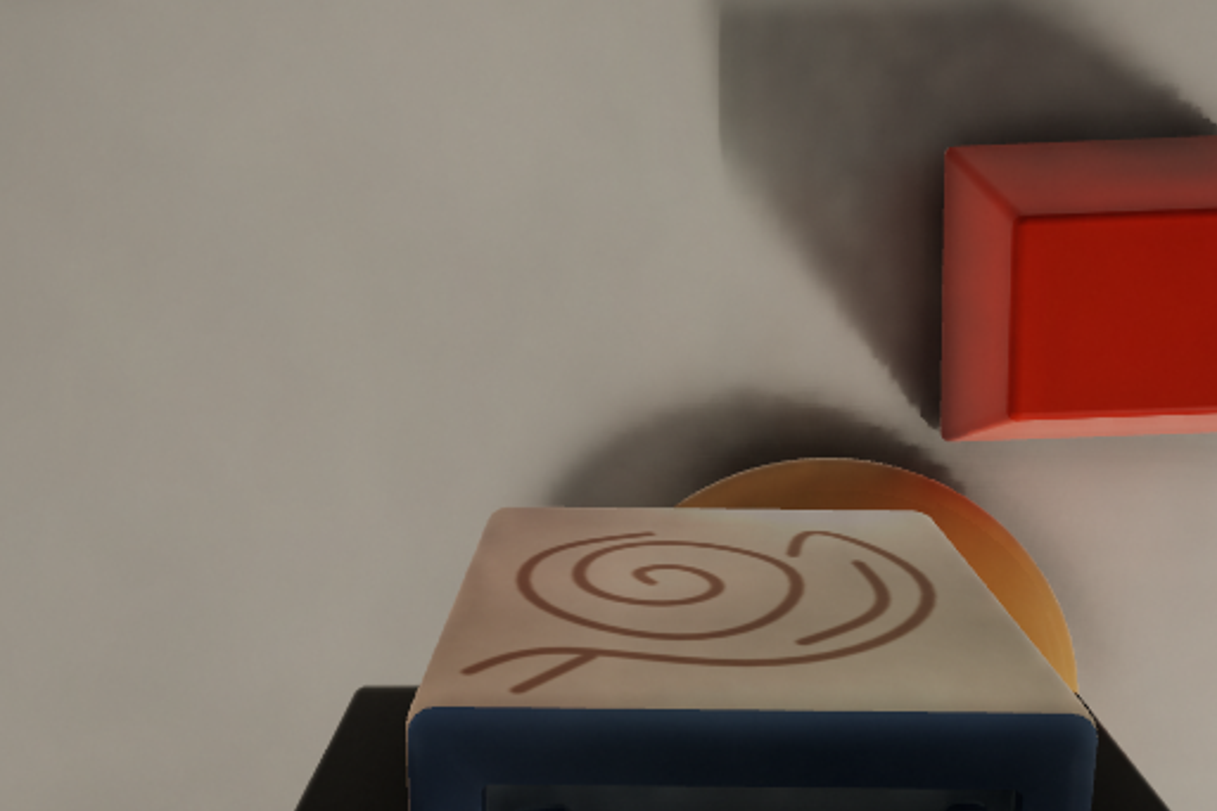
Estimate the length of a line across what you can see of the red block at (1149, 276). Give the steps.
Real size: about 4.0 cm
Edges: (1145, 137), (1155, 433)
Apparent size = sqrt((1155 - 1145)^2 + (433 - 137)^2) = 296 px
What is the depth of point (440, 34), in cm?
16.3
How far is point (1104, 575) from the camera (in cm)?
17.5
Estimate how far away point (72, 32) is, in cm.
16.3
